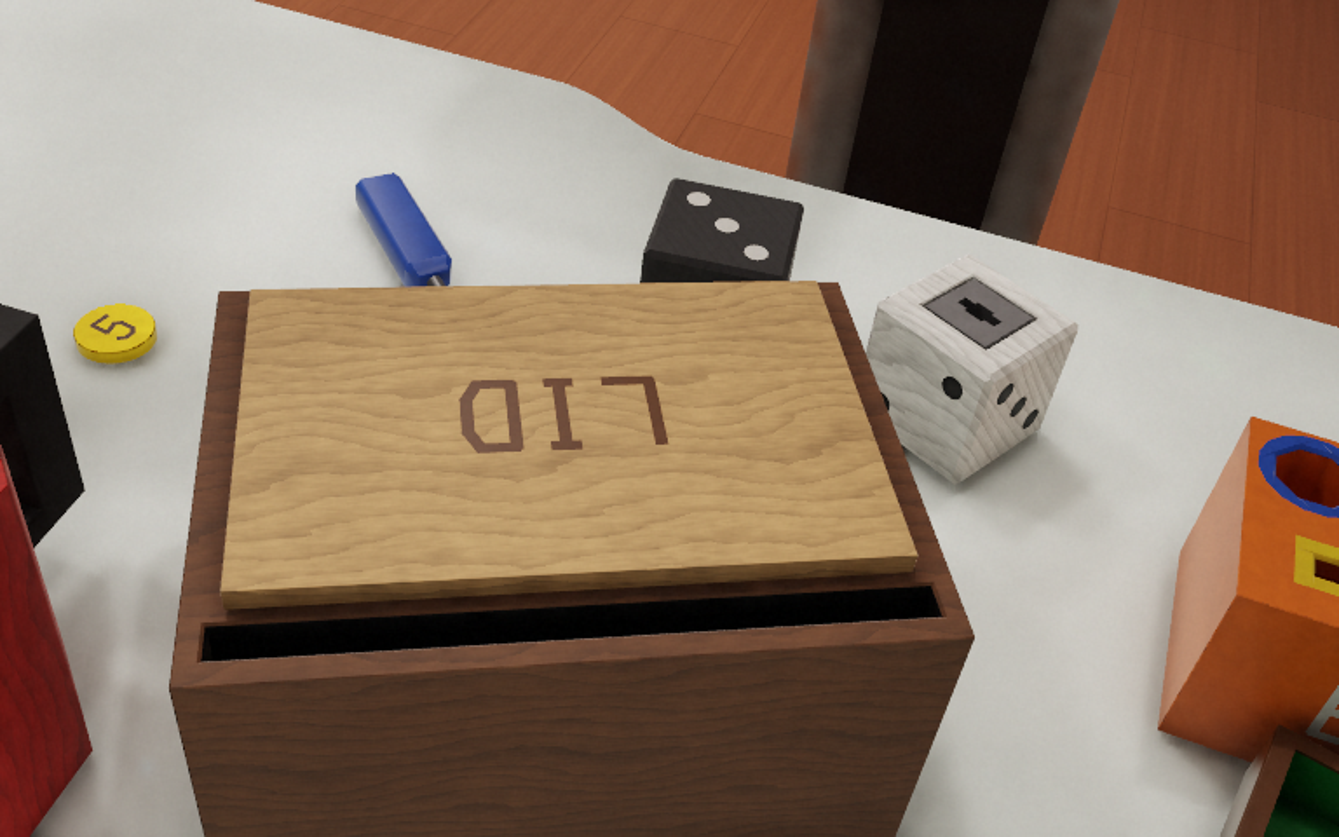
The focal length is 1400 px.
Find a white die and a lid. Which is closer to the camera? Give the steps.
White die: at (982, 408), depth ≈ 43.5 cm
Lid: at (781, 459), depth ≈ 33.0 cm
Comparison: 33.0 < 43.5
Answer: lid
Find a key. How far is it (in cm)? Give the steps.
Pixel: (387, 208)
Edge pixels: (381, 245), (427, 219)
Size in pixels = √((427 − 381)² + (245 − 219)²) = 53 px
True size ≈ 1.9 cm
Depth = focal length × true size ÷ size in pixels = 1400 × 1.9 ÷ 53 = 50.2 cm
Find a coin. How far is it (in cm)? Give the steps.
Pixel: (100, 325)
Edge pixels: (75, 340), (156, 327)
Size in pixels = √((156 − 75)² + (340 − 327)²) = 82 px
True size ≈ 2.6 cm
Depth = focal length × true size ÷ size in pixels = 1400 × 2.6 ÷ 82 = 44.4 cm
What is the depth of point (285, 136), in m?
0.57
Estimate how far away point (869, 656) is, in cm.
30.3
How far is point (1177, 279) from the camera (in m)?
1.86
